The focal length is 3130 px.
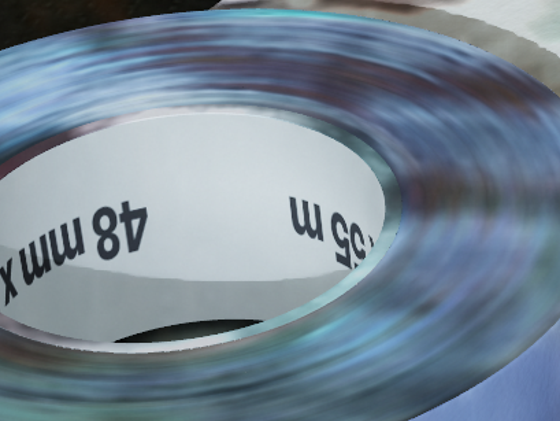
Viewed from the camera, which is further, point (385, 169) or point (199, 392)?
point (385, 169)

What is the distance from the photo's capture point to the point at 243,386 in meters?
0.502

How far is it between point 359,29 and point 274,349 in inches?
4.24

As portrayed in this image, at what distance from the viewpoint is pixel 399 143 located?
0.562 meters

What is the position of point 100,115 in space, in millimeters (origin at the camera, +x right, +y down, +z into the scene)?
(-33, -18, 582)

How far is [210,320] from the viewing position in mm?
606

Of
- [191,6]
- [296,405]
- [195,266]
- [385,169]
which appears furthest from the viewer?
[191,6]

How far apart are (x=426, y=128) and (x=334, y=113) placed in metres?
0.019

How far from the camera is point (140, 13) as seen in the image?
720mm

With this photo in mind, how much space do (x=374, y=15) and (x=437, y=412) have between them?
0.195 meters

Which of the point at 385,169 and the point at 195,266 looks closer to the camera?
the point at 385,169

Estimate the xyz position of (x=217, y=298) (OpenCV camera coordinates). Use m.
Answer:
(-0.012, 0.017, 0.600)

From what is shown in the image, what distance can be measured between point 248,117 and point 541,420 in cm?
9.7

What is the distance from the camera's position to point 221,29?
0.606 m

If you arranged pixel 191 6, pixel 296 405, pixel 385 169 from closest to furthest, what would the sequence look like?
1. pixel 296 405
2. pixel 385 169
3. pixel 191 6

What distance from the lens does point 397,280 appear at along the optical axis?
524mm

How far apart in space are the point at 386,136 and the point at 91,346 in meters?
0.078

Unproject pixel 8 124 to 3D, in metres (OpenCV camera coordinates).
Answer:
(-0.050, -0.016, 0.583)

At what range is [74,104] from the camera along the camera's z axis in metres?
0.586

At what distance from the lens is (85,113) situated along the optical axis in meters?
0.583

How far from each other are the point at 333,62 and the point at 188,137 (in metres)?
0.032

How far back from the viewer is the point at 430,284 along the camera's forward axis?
0.521 m
